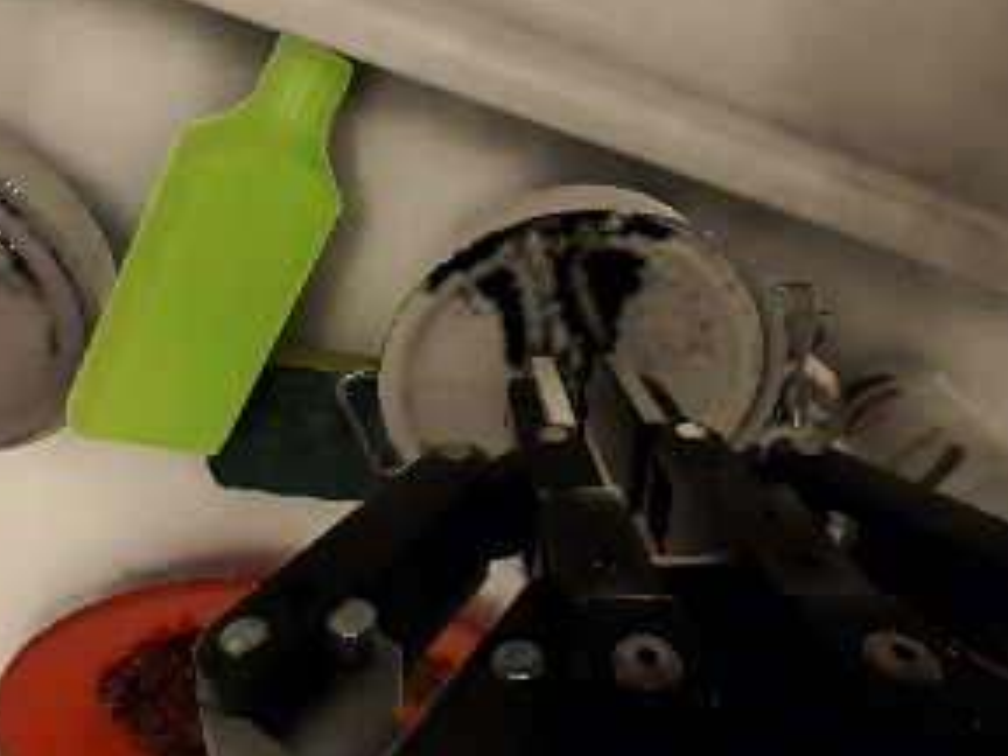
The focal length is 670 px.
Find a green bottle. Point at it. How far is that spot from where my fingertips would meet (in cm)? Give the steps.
Where the fingertips would meet: at (576, 396), depth ≈ 16.9 cm
Green bottle: at (267, 236), depth ≈ 16.7 cm
Forward = object depth - fingertip depth = 16.7 - 16.9 = -0.2 cm
Right of the fingertips ≈ -7.6 cm
Down from the fingertips ≈ -4.0 cm
Straight-line distance = sqrt(forward^2 + right^2 + down^2) = sqrt((-0.2)^2 + (-7.6)^2 + (-4.0)^2) = 8.6 cm
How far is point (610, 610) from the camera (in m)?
0.07
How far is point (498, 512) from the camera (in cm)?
11.6
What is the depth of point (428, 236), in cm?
19.6
